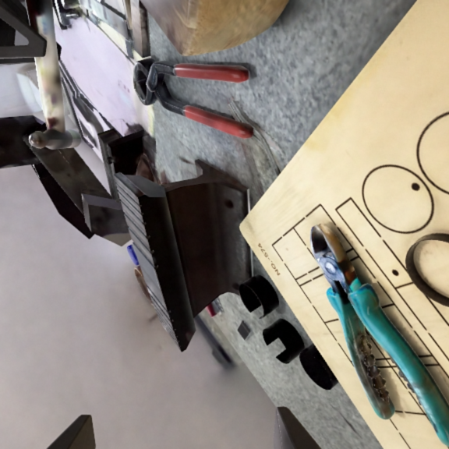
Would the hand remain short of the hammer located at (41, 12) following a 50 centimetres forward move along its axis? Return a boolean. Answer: false
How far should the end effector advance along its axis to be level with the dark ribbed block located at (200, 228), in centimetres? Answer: around 30.5 centimetres
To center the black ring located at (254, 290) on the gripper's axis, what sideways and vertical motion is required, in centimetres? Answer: 6.4 centimetres right, 11.8 centimetres down
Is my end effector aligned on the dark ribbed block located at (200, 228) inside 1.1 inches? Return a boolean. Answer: false
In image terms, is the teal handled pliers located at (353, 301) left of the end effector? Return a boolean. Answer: false
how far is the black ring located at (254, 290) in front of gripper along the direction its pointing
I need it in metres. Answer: around 0.279 metres
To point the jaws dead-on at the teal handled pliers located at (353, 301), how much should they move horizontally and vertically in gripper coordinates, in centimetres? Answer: 11.1 centimetres right, 4.4 centimetres down
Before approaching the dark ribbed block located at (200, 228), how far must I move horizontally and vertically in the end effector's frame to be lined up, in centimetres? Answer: 0.2 centimetres right, 5.1 centimetres down
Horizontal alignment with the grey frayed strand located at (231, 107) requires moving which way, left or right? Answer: right
